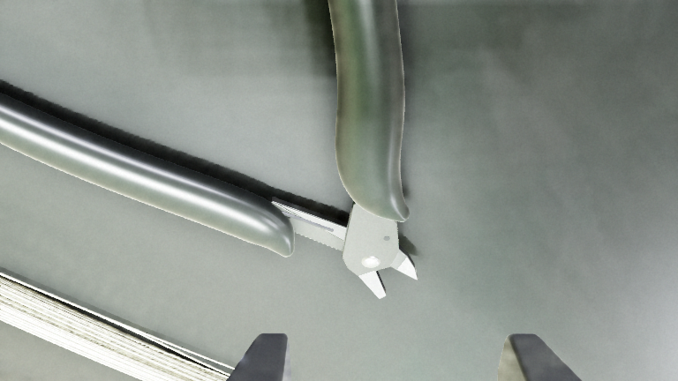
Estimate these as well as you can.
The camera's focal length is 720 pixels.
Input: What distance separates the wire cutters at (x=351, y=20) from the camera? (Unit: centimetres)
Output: About 12.5 cm
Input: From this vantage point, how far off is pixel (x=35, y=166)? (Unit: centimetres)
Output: About 16.1 cm
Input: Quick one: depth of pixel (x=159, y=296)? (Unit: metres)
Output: About 0.198 m
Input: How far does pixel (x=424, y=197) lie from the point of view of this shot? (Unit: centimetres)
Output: About 17.1 cm
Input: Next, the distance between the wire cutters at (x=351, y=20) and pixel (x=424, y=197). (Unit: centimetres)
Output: About 5.8 cm
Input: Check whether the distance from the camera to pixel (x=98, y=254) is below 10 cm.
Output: Nope
